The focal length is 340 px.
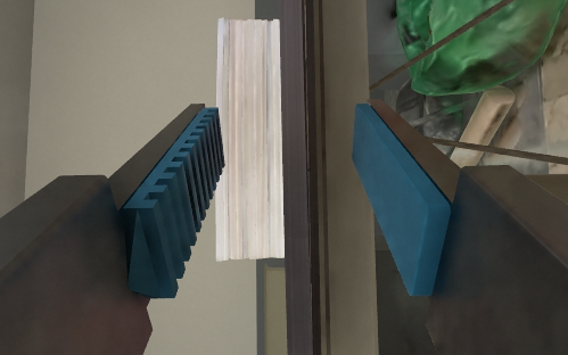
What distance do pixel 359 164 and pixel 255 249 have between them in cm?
59.9

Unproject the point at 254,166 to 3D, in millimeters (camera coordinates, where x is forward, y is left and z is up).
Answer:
(667, 58, 21)

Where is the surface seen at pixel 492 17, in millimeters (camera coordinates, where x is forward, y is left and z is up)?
(906, -572, 439)

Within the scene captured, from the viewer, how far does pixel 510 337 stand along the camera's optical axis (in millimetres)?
31

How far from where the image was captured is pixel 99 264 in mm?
38

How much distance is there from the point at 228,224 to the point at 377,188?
2.006 ft

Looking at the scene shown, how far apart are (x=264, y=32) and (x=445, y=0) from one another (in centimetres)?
59.2

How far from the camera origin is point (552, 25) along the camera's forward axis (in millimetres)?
883

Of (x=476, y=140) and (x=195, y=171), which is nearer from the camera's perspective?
(x=195, y=171)

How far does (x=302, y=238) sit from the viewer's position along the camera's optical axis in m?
0.076

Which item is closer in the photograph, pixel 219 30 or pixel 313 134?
pixel 313 134

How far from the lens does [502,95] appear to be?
3.529ft

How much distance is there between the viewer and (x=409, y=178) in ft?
0.159

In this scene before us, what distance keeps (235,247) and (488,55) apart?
3.056 feet

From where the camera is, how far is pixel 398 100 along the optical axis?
1.636 meters

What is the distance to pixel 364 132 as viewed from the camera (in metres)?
0.075

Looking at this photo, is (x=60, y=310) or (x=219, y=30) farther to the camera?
(x=219, y=30)
